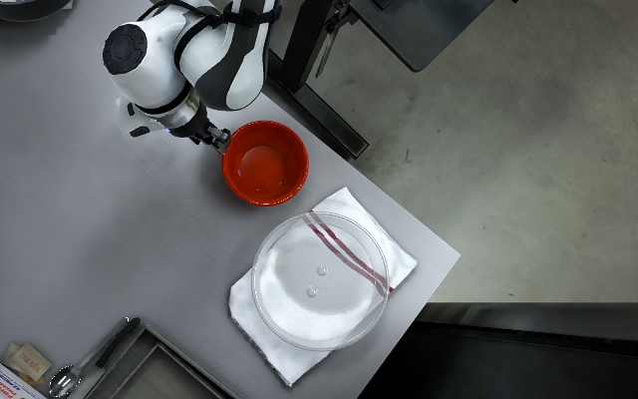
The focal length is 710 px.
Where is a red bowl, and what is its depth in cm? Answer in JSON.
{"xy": [270, 168], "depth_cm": 138.3}
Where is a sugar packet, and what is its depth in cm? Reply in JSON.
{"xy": [25, 359], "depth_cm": 126.2}
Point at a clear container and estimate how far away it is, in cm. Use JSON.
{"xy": [315, 262], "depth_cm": 137.0}
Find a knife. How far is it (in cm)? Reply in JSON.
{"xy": [81, 393], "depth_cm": 127.0}
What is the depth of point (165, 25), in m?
0.952
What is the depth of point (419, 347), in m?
1.496
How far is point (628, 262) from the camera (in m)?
2.469
